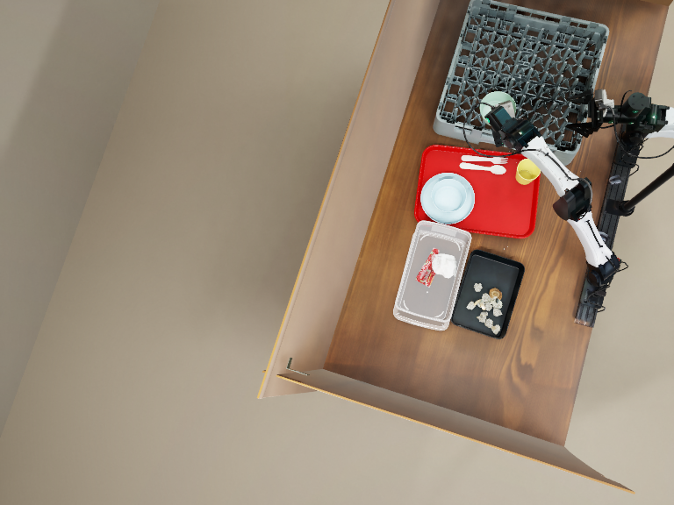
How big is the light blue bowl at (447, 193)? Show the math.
Physical size: about 12.1 cm
Edges: (431, 195), (466, 195)
Apparent size = 466 - 431 = 35 px
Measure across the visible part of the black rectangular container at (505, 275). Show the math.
Physical size: about 26.8 cm
Edges: (476, 332), (499, 256)
Apparent size = sqrt((499 - 476)^2 + (332 - 256)^2) = 79 px
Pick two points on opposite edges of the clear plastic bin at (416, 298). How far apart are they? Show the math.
Physical size: about 32.4 cm
Edges: (421, 317), (445, 224)
Apparent size = sqrt((445 - 421)^2 + (317 - 224)^2) = 96 px
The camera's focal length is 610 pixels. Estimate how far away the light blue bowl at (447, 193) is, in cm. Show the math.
Depth = focal length * physical size / apparent size = 610 * 12.1 / 35 = 210.9 cm
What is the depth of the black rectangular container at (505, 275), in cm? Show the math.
Depth = focal length * physical size / apparent size = 610 * 26.8 / 79 = 206.9 cm
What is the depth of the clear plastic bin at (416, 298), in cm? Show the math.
Depth = focal length * physical size / apparent size = 610 * 32.4 / 96 = 205.9 cm
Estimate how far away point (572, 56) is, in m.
2.174
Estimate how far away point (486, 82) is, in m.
2.204
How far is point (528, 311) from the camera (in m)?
2.028
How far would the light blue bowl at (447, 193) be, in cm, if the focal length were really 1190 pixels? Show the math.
Depth = focal length * physical size / apparent size = 1190 * 12.1 / 35 = 411.4 cm
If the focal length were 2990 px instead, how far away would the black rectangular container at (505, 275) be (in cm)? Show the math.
Depth = focal length * physical size / apparent size = 2990 * 26.8 / 79 = 1014.3 cm
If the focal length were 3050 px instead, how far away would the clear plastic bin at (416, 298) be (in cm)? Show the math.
Depth = focal length * physical size / apparent size = 3050 * 32.4 / 96 = 1029.4 cm
